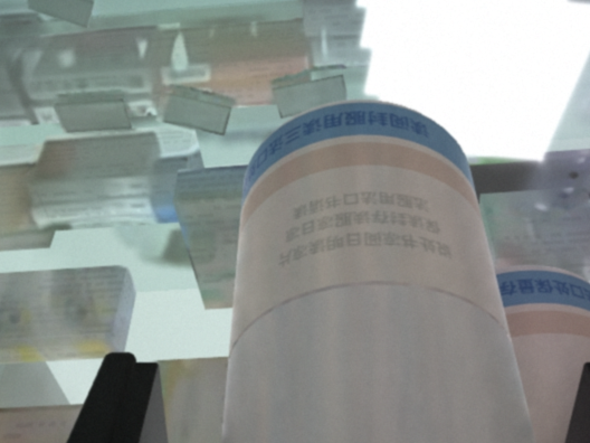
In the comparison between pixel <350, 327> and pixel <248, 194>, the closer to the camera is pixel <350, 327>.
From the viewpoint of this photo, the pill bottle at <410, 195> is 10.5 cm away.
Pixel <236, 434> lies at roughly 8.9 cm from the camera.
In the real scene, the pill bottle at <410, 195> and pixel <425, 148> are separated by 1.3 cm, point to point.
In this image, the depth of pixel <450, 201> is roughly 10.8 cm.
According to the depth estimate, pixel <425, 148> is 11.4 cm from the camera.
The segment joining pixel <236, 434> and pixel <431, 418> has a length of 2.4 cm.
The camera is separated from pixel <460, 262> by 9.9 cm.
